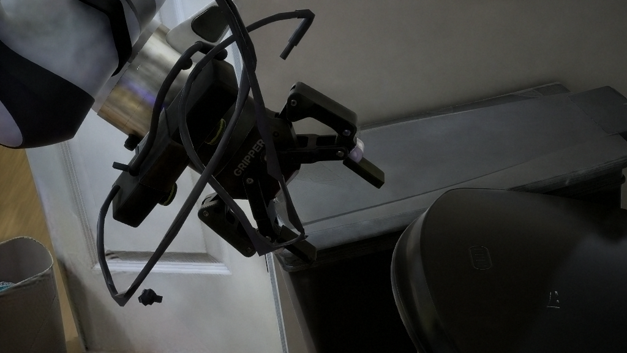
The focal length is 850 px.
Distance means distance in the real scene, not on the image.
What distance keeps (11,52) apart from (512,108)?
0.732 meters

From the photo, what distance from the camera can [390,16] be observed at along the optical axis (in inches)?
42.52

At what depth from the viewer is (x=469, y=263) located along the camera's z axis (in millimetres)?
715

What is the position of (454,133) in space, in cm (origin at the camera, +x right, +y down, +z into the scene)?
(17.4, -5.4, 105.5)

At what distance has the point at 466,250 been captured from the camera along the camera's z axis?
0.736 metres

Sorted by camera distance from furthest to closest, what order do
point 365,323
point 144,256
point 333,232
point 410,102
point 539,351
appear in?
point 144,256, point 410,102, point 365,323, point 333,232, point 539,351

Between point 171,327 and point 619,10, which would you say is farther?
point 171,327

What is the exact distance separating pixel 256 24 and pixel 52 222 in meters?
1.197

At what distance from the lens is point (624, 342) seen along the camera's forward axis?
632 mm

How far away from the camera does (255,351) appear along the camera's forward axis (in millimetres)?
1665

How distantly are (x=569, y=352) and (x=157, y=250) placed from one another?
0.307 m

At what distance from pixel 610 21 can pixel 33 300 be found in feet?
3.636

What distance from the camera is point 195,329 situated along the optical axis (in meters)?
1.678

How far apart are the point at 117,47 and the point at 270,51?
1.779ft

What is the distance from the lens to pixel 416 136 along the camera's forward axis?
1.068 metres

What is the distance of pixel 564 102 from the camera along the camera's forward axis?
1069 millimetres

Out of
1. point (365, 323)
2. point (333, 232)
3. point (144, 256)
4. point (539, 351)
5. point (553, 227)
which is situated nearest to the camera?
point (539, 351)

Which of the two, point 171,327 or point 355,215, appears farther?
point 171,327

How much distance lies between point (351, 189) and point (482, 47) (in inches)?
11.27

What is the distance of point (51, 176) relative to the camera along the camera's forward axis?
160.1 centimetres

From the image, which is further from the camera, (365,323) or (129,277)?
(129,277)

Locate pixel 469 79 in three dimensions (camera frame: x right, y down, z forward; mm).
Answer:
(207, -128, 1128)

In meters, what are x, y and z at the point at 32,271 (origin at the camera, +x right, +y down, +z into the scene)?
(-0.574, 0.193, 1.737)
